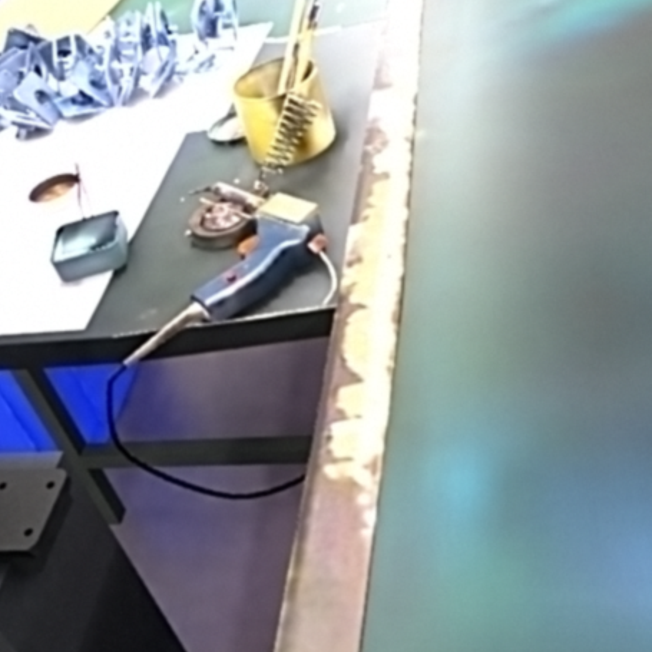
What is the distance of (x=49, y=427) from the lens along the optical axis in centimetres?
147.0

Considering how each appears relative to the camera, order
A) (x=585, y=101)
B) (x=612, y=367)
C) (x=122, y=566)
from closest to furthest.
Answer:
(x=612, y=367) < (x=122, y=566) < (x=585, y=101)

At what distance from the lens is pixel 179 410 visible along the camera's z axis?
181.0cm

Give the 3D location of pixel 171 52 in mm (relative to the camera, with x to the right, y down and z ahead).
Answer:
(-195, -343, 1154)

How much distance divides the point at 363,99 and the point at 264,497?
2.646ft

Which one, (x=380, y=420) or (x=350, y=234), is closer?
(x=380, y=420)

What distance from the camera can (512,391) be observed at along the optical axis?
643 mm

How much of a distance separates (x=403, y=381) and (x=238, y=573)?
0.907m

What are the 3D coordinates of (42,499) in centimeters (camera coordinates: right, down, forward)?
(-19.8, 12.0, 63.9)

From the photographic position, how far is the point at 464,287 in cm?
73.7

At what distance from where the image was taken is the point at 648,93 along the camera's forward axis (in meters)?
0.881

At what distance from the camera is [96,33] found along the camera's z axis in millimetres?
1273

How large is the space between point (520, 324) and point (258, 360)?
1.210 meters

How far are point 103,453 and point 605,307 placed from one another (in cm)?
101.7

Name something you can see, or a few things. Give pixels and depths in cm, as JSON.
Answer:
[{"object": "soldering iron", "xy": [281, 218], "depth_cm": 80.6}]

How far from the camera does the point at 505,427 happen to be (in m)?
0.621

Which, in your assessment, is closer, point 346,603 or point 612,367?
point 346,603

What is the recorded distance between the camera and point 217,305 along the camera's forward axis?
757 millimetres
